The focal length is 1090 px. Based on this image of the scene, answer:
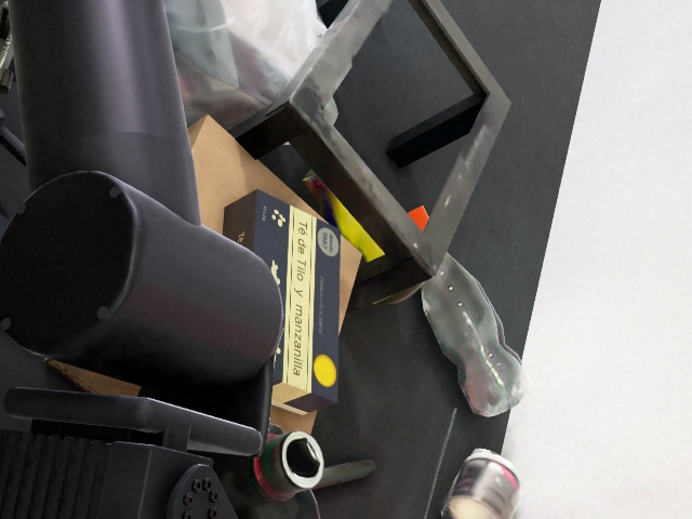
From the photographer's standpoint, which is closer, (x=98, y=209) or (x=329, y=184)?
(x=98, y=209)

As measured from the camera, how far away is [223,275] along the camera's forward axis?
1.544ft

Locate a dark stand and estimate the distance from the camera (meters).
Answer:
(373, 209), 0.915 meters

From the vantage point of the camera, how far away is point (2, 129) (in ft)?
2.65

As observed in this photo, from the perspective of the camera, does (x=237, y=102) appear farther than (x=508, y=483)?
No

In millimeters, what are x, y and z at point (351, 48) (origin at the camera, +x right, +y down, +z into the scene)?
(5, -187, 963)

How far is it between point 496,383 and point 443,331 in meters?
0.08

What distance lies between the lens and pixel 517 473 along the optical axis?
3.523 ft

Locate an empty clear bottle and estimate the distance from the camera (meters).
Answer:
(492, 370), 1.116 meters

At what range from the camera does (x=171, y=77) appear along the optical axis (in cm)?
50.6

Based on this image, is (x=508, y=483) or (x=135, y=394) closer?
(x=135, y=394)

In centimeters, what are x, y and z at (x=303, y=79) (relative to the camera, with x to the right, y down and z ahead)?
(-3.5, -14.8, 89.6)

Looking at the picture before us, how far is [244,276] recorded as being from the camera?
488 mm

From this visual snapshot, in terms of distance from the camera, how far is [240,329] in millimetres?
482

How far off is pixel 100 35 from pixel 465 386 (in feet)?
2.38

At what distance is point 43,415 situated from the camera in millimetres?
448

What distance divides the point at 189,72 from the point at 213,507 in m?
0.53

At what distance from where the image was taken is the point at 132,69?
0.48m

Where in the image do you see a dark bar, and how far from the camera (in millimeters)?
(357, 471), 984 millimeters

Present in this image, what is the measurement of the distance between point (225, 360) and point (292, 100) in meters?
0.43
